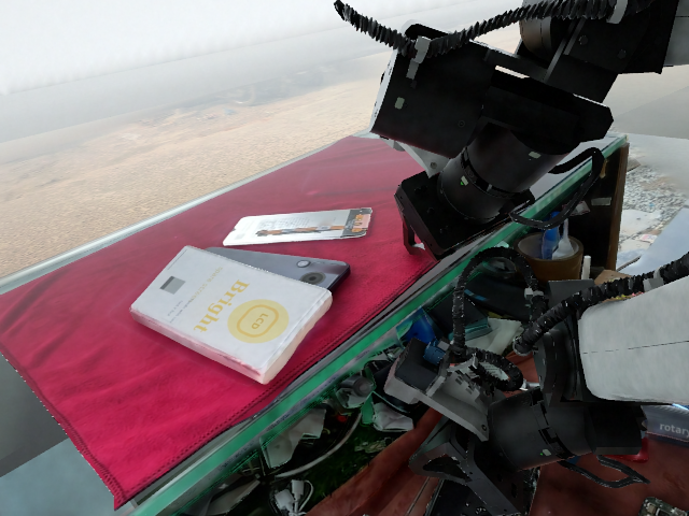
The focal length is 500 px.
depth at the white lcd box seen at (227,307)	40.3 cm
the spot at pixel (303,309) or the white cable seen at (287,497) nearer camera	the spot at pixel (303,309)
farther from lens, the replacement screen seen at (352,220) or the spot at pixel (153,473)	the replacement screen seen at (352,220)
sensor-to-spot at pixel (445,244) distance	38.0 cm
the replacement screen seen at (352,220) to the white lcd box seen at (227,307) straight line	20.6 cm
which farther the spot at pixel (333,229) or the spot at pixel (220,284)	the spot at pixel (333,229)
